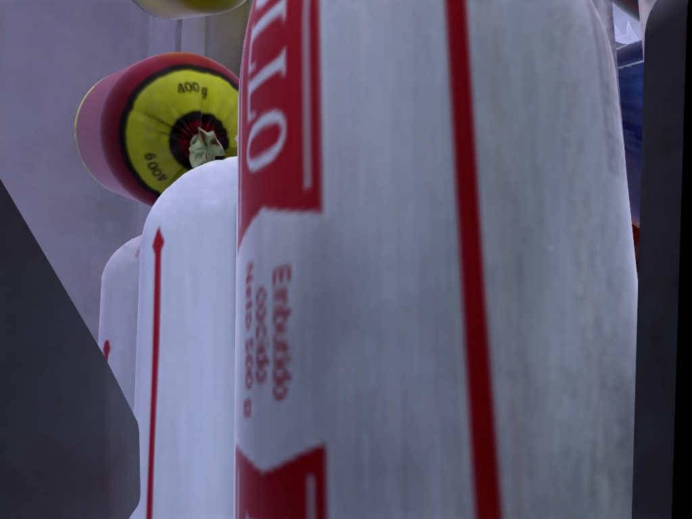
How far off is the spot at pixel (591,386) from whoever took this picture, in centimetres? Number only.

9.0

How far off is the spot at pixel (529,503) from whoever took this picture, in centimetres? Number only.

8.4

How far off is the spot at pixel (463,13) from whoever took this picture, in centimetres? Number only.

9.7

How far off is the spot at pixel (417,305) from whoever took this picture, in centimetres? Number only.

9.0

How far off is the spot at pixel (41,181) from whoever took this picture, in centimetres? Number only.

50.9

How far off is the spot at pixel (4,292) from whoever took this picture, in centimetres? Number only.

6.7

